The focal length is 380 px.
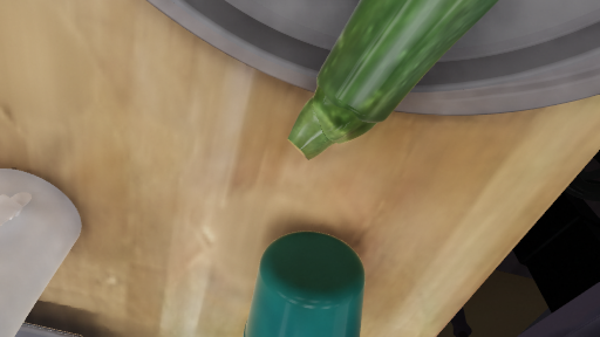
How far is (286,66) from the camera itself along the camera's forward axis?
0.16 m

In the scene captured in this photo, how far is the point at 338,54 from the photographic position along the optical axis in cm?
13.9

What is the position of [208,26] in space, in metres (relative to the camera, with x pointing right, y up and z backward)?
(-0.037, 0.058, -0.156)

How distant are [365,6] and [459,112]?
7.1 centimetres

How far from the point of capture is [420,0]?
0.389ft

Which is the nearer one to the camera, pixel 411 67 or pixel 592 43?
pixel 411 67

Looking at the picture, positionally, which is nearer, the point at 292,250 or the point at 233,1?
the point at 233,1

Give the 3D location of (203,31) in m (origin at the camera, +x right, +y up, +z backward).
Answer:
(-0.040, 0.056, -0.157)

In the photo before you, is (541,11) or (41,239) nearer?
(541,11)

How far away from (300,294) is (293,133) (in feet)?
0.26

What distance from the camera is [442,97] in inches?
6.65

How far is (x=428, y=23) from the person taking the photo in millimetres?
122

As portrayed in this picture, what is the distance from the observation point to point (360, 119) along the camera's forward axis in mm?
144

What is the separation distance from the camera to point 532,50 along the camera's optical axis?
0.16m

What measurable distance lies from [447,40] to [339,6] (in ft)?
0.17

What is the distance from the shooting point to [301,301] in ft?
0.60

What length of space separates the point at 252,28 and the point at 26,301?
0.17m

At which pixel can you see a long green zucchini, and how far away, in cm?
(345,81), 13.7 cm
